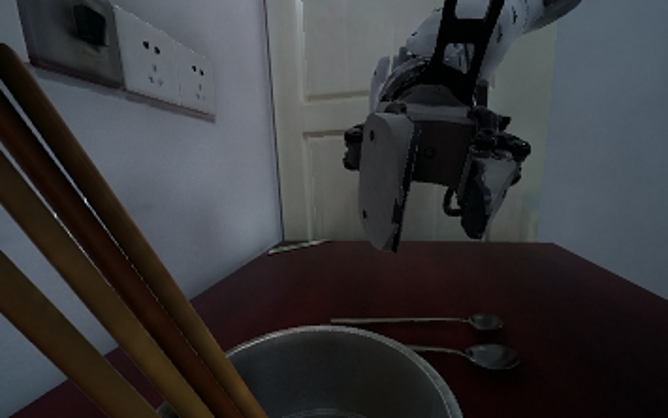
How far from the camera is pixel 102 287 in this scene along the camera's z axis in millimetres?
77

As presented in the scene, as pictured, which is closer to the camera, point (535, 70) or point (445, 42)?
point (445, 42)

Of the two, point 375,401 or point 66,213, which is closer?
point 66,213

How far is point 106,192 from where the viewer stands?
9.2 centimetres

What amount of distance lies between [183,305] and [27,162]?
2.25 inches

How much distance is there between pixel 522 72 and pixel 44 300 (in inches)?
30.61

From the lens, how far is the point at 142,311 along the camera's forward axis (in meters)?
0.085

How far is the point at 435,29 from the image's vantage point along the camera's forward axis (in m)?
0.285

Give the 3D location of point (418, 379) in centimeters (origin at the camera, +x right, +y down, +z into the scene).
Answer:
(2.9, 5.7, 9.1)

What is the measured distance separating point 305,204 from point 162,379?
0.676 m

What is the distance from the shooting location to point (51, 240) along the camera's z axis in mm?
74

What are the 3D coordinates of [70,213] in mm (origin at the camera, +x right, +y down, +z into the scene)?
(-73, 2, 85)

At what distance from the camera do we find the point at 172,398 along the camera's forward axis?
0.077 meters

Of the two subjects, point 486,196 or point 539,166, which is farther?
point 539,166

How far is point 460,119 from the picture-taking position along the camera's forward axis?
163 mm

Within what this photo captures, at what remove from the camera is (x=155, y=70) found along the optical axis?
14.95 inches

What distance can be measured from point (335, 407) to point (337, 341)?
0.104ft
